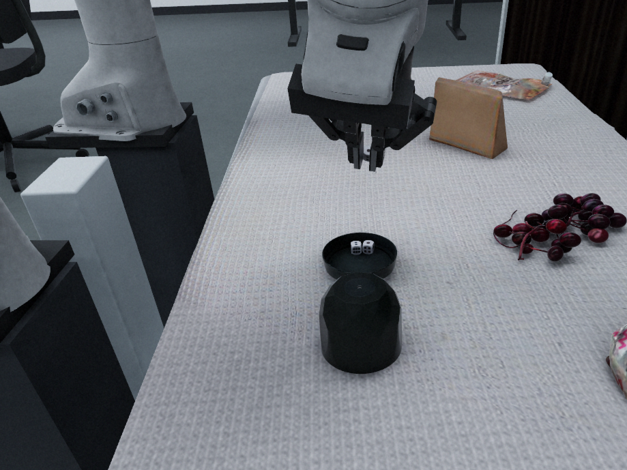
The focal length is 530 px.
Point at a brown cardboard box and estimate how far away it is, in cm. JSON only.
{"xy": [463, 113], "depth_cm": 79.9}
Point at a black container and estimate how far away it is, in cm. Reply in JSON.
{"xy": [372, 335], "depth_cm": 42.9}
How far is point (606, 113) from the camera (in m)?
1.29
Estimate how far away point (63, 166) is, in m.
0.75
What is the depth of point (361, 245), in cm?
58.8
